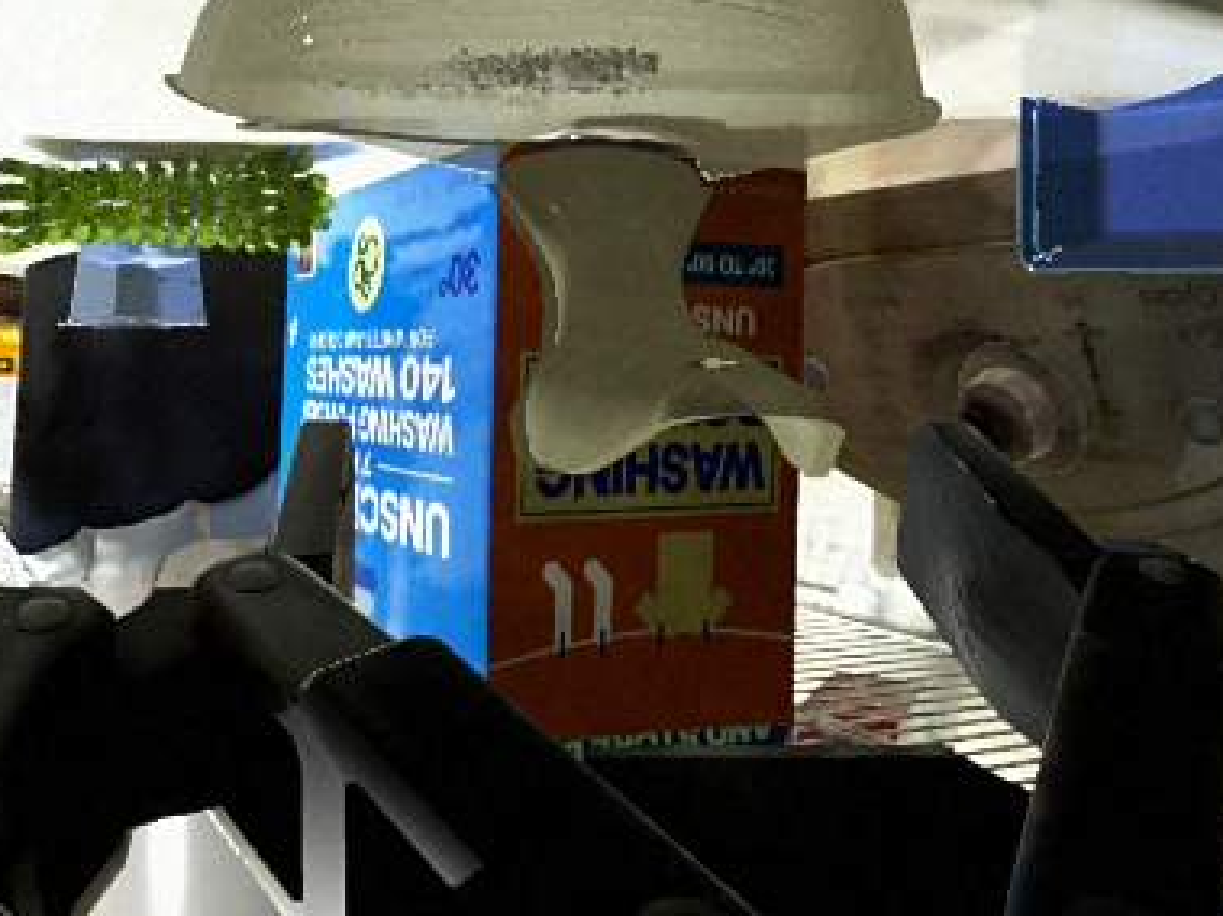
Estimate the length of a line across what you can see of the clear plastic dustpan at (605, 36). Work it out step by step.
Physical size: about 16.0 cm
Edges: (197, 25), (916, 46)
Size in pixels = sqrt((916 - 197)^2 + (46 - 25)^2) = 719 px
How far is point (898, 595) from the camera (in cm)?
108.6
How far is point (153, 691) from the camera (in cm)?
11.5
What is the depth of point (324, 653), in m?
0.11
